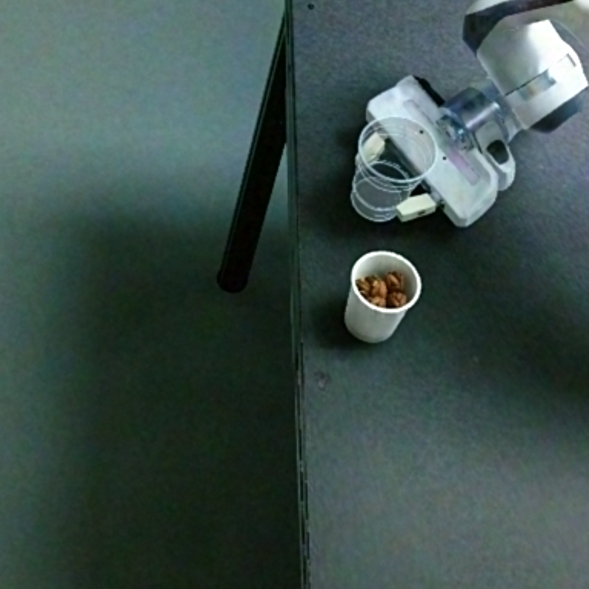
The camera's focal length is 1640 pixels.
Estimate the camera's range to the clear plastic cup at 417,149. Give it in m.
2.03 m
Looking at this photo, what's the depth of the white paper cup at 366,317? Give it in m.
1.94 m
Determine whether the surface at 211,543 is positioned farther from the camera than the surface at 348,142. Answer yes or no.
yes
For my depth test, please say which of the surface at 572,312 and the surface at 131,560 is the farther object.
the surface at 131,560
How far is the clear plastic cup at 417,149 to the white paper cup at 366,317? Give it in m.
0.24 m
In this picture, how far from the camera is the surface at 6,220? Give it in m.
2.91 m
